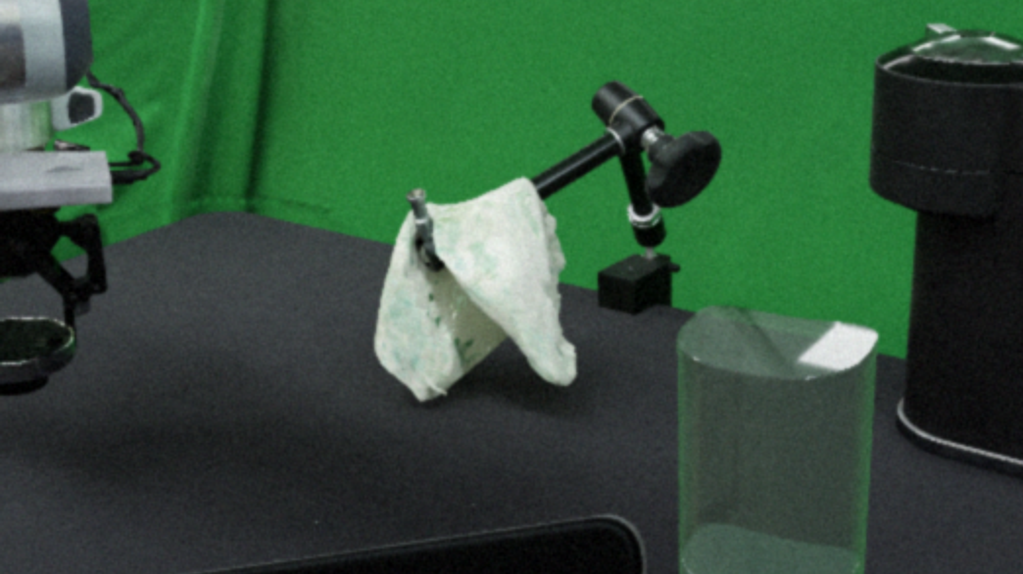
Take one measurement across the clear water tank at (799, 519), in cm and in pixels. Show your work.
Real size ~ 9.6 cm
Endpoints: (680, 512), (865, 523)
Size in the image = sqrt((865 - 680)**2 + (523 - 512)**2) = 185 px
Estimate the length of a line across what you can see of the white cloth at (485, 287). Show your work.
Real size ~ 14.4 cm
Endpoints: (380, 299), (558, 280)
Size in the image = sqrt((558 - 380)**2 + (299 - 280)**2) = 179 px
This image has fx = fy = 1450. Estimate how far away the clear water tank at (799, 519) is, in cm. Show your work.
Distance from the camera = focal length * real size / size in the image = 1450 * 9.6 / 185 = 75.2 cm
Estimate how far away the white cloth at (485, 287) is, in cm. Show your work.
Distance from the camera = focal length * real size / size in the image = 1450 * 14.4 / 179 = 116.6 cm
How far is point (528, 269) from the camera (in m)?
1.138
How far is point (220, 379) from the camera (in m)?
1.249
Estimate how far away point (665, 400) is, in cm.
120.5
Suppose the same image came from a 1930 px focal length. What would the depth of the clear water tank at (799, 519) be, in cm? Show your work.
Distance from the camera = focal length * real size / size in the image = 1930 * 9.6 / 185 = 100.2 cm
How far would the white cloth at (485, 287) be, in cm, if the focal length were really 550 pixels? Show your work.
Distance from the camera = focal length * real size / size in the image = 550 * 14.4 / 179 = 44.2 cm
